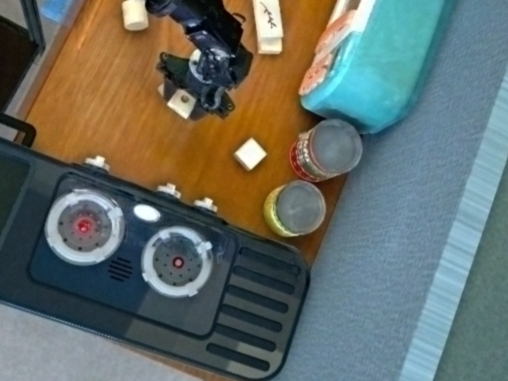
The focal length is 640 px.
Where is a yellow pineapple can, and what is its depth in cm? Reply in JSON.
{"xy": [301, 199], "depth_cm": 79.5}
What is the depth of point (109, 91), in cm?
80.4
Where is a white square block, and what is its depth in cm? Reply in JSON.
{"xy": [250, 158], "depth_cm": 82.0}
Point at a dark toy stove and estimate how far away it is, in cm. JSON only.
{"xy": [70, 261], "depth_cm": 73.0}
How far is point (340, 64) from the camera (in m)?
0.723
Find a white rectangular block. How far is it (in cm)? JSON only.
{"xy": [266, 29], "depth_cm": 83.1}
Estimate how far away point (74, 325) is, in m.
0.724
